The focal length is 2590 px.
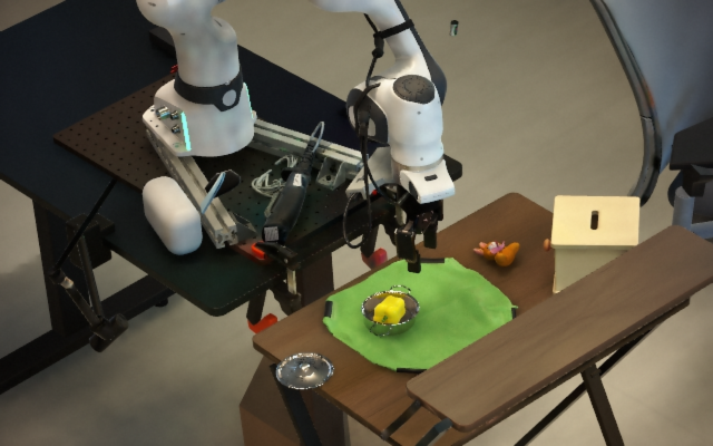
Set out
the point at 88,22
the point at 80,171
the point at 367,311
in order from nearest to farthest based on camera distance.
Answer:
the point at 367,311, the point at 80,171, the point at 88,22

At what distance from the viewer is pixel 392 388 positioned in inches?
169.79

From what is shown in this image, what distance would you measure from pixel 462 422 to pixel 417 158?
474 millimetres

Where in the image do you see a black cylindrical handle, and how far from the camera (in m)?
[285, 220], 4.556 m

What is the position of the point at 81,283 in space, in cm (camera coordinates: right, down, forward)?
(-57.9, 12.8, 546.7)

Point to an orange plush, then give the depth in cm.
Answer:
(495,251), 456.0 cm

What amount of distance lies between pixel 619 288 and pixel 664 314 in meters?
0.181

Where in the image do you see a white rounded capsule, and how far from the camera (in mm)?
[163, 196], 4573 mm

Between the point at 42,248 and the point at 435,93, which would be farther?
the point at 42,248

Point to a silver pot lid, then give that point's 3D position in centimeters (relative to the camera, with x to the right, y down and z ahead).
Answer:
[320,371], at (-6.1, 25.0, 435.4)

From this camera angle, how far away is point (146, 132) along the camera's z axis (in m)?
4.872

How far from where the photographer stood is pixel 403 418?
163.06 inches

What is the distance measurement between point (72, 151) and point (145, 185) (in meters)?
0.297

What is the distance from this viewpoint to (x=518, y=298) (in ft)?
14.758

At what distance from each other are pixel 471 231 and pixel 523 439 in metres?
0.612

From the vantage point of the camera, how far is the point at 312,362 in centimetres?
437.3

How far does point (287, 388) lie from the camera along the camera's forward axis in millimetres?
4425

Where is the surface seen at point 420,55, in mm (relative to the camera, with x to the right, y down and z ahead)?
(107, -280, 4331)

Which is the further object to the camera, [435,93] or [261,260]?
[261,260]

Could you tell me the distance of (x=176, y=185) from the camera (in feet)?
15.119

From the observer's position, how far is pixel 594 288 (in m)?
4.300
